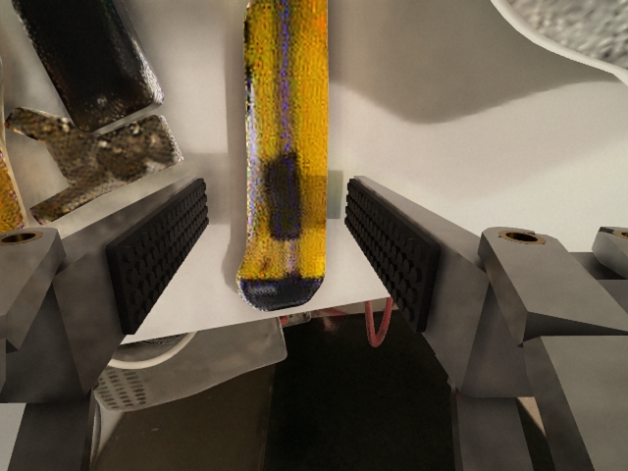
**How far sideways must you move the gripper to be aligned with the point at column 104, row 173 (centimetres)?**
7.5 left

**L/R offset to the point at column 41, row 130 from the tips (centimetres)?**
9.9 left

**What distance is the point at column 109, row 166 from the robot's fingertips (centimetres)?**
7.4

**How far forward along the approach axis does the point at column 41, row 130 sit relative to the gripper's fingertips (centimetres)?**
1.1

**Using the camera on my hand, how far up or down is the point at column 104, row 173 from where I point (centimetres)?**
1.0 up

